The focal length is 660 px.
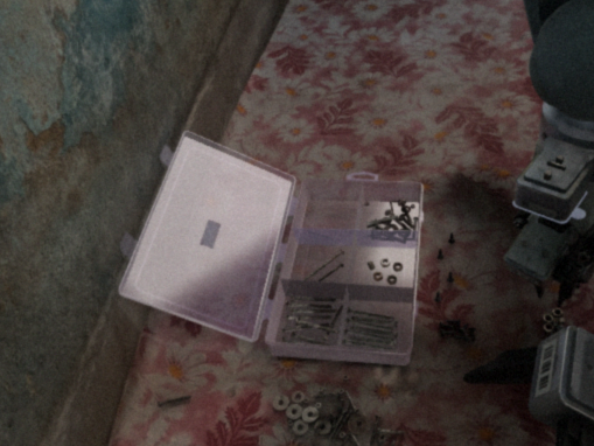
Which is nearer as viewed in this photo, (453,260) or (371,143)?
(453,260)

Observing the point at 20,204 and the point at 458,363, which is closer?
the point at 20,204

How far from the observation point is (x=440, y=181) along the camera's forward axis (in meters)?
0.860

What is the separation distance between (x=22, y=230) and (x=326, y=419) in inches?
13.34

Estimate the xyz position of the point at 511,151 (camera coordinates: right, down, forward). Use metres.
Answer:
(0.290, -0.097, 0.876)

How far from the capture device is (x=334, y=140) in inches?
37.33

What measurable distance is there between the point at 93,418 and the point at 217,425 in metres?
0.123

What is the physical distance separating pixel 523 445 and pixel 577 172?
28.6 centimetres

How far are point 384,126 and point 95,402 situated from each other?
544 mm

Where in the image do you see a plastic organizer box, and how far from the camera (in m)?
(242, 208), 0.800 m

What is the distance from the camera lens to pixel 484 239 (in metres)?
0.784

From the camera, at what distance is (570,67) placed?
443mm

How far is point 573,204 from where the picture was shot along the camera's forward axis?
18.75 inches

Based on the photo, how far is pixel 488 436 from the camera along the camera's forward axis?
24.72 inches

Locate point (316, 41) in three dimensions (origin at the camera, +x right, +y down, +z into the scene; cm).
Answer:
(3.5, -31.4, 112.8)

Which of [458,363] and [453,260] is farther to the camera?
[453,260]

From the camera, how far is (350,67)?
106.2 cm

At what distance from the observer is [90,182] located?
63.1cm
